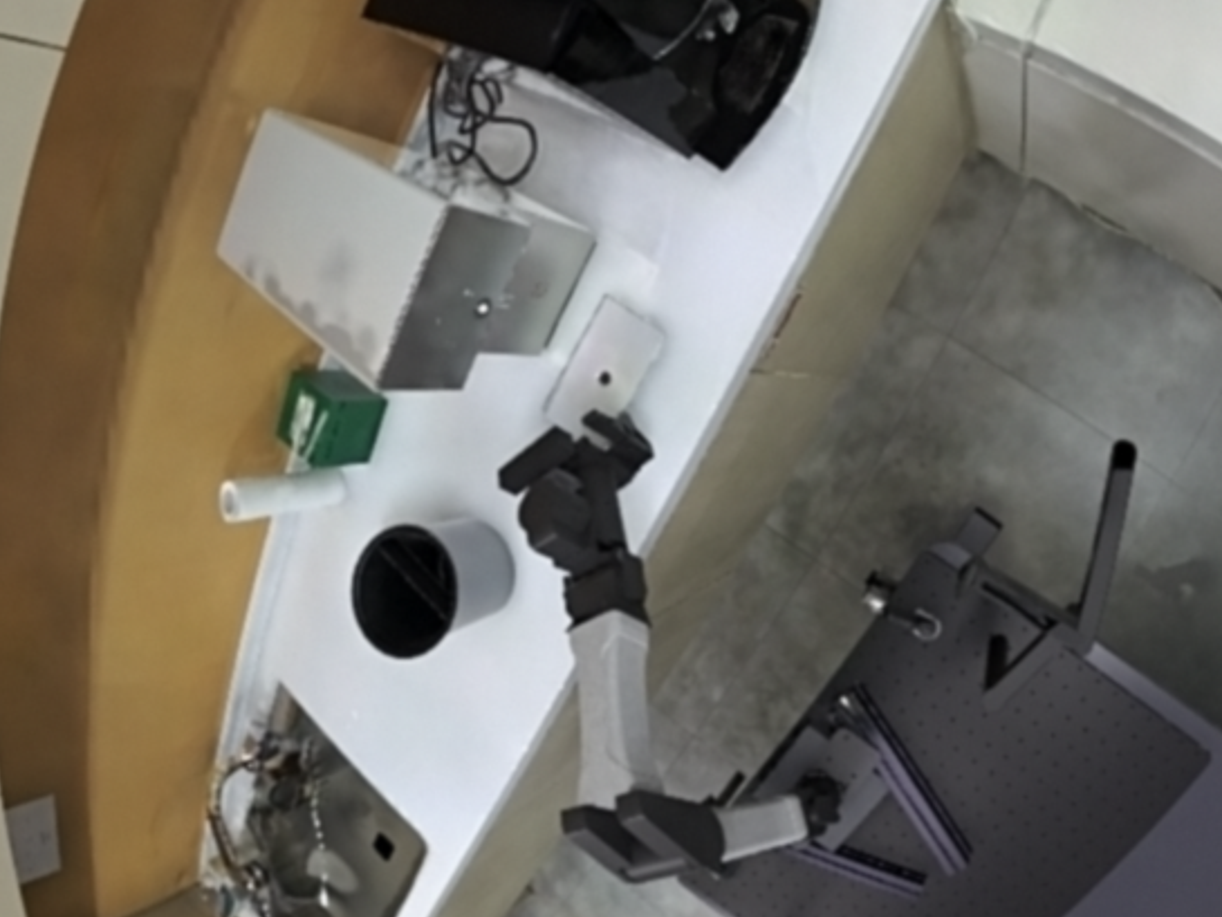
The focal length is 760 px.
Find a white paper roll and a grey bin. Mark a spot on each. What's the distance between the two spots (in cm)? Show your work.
White paper roll: at (250, 498), depth: about 104.2 cm
Grey bin: at (480, 570), depth: about 98.2 cm
Difference across the image: about 38.1 cm
Depth difference = 104.2 - 98.2 = 6.0 cm
Distance = sqrt(difference across the image^2 + depth difference^2) = sqrt(38.1^2 + 6.0^2) = 38.6 cm
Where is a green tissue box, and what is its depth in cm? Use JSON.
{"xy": [337, 438], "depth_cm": 109.3}
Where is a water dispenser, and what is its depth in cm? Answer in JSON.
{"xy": [413, 317], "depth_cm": 62.7}
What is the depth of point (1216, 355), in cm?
124.8
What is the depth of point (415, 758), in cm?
119.1
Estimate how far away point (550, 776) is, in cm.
138.0
